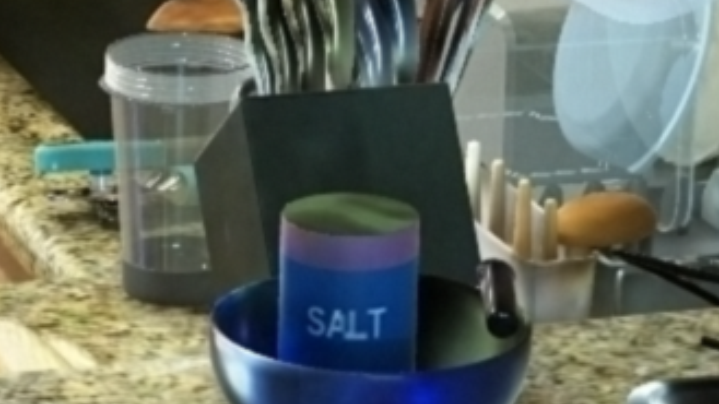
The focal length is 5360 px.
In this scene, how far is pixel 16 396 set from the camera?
2.908 meters

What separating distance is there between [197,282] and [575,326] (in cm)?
42.2

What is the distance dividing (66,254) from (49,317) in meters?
0.129

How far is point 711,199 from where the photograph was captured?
3526 mm

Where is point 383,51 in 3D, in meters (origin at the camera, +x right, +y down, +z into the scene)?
(0.014, -0.089, 3.160)

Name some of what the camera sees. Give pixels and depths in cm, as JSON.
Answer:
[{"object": "blue bowl", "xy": [464, 370], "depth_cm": 277.9}]

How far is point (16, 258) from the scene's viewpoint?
11.813ft

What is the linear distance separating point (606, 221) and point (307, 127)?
0.245 meters

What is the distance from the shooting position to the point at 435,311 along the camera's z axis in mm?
2921

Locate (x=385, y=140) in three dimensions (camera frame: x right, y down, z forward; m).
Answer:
(0.015, -0.035, 3.100)

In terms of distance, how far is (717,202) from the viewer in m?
3.517

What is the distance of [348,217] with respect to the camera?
2.822 metres

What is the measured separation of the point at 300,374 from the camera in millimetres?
2772

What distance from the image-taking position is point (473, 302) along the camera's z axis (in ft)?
9.536

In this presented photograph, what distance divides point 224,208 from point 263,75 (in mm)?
103
